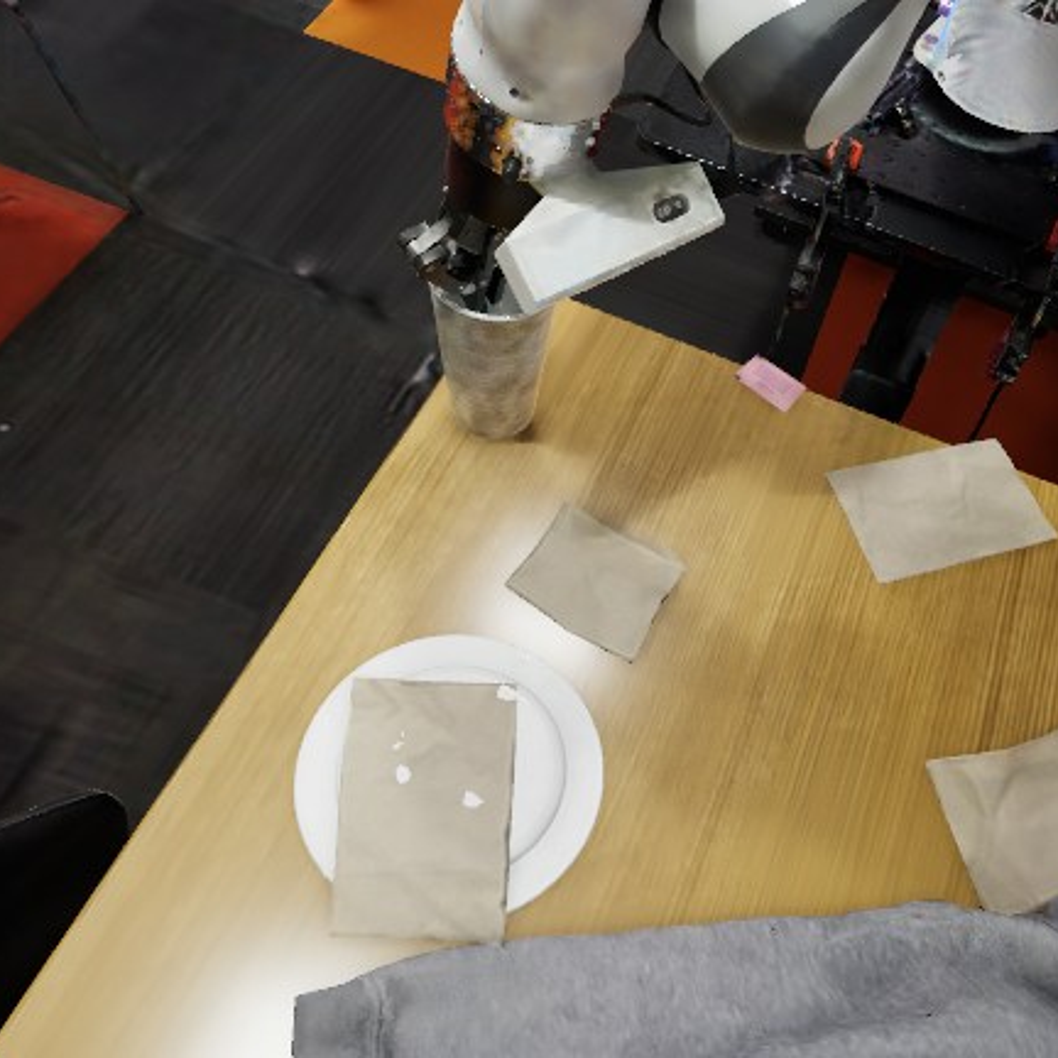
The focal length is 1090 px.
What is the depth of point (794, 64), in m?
0.499
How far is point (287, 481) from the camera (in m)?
1.683
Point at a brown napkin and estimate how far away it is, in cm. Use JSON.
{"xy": [385, 826], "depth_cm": 65.1}
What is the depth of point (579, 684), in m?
0.734
